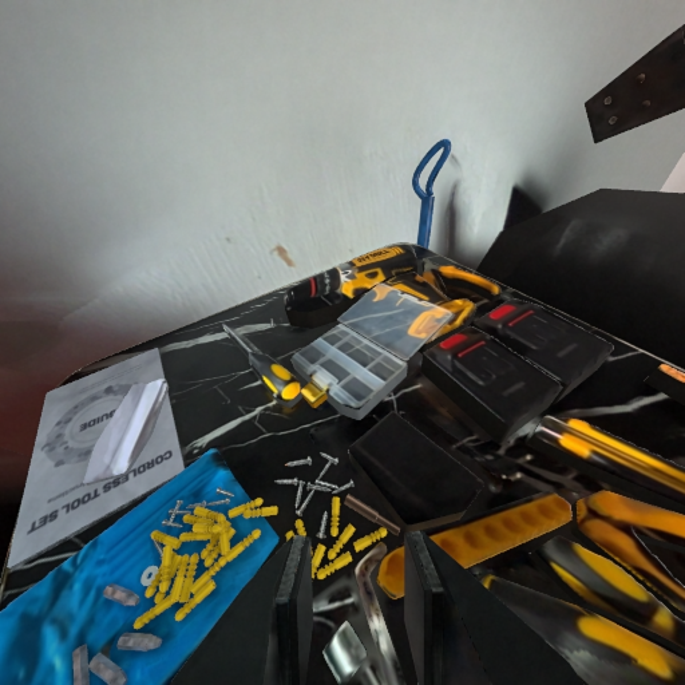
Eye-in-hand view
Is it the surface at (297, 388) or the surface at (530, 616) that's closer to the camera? the surface at (530, 616)
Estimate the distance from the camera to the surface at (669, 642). ~136 millimeters
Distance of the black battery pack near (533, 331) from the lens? ~253 millimeters
